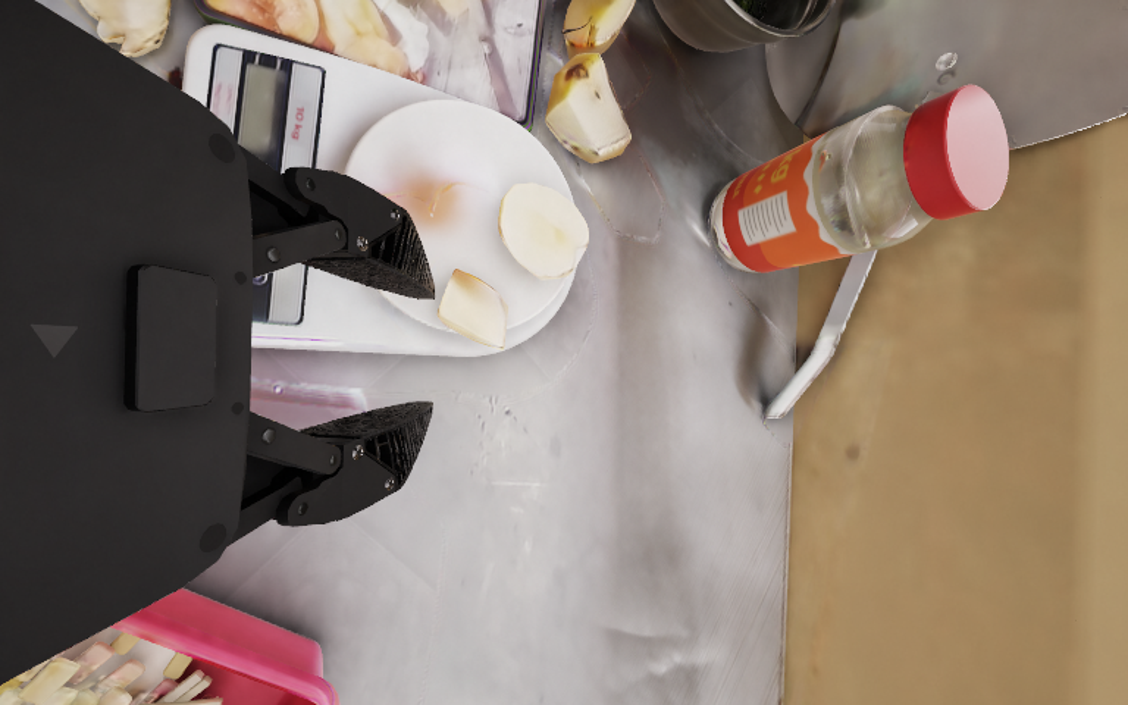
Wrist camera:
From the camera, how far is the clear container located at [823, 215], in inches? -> 10.9 inches
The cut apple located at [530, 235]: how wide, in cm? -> 6.1 centimeters
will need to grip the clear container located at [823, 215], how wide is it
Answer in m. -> 0.089 meters
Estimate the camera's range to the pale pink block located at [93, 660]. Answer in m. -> 0.198 meters
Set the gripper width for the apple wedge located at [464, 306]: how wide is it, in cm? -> 4.0 centimeters
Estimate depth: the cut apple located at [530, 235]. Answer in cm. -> 24.3 centimeters
